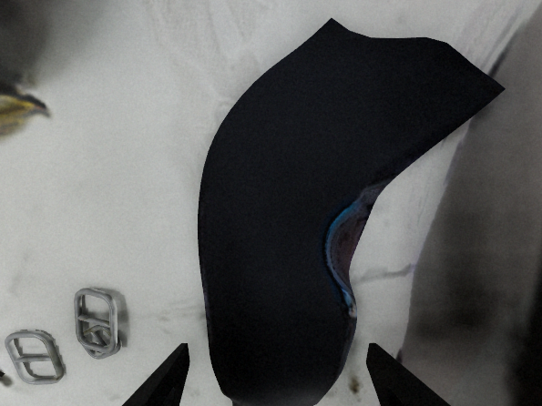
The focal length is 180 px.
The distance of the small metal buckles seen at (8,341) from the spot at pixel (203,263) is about 12.4 cm.
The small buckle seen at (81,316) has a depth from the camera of 9.3 cm.
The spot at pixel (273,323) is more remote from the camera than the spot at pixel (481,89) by 2.6 cm.
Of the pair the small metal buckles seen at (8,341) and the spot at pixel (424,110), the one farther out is the small metal buckles seen at (8,341).
